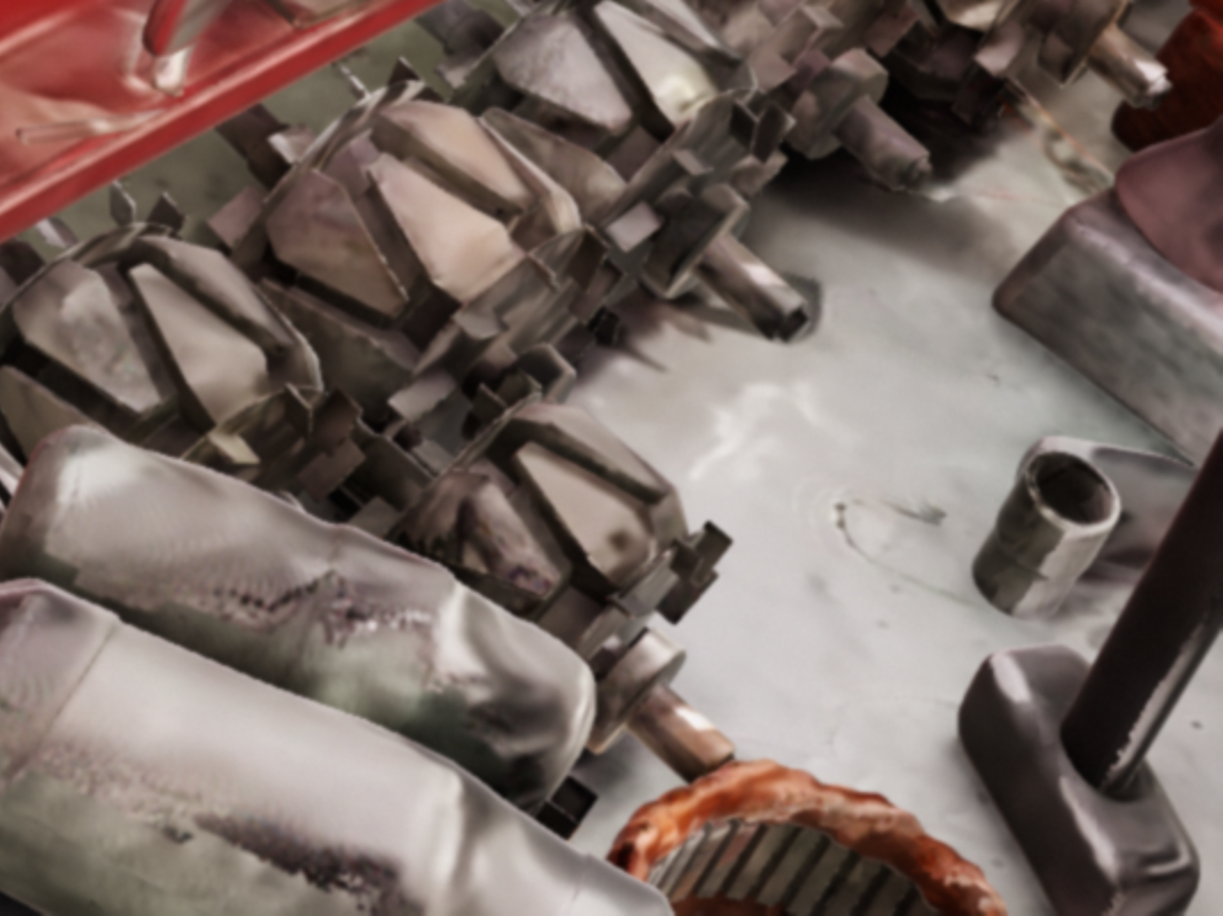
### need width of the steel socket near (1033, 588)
0.03 m.

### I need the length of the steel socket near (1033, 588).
0.05 m.

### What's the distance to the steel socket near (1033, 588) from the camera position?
1.45 m.

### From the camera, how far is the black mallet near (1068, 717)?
1.37 m.

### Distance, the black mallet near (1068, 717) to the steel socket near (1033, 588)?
0.08 m.

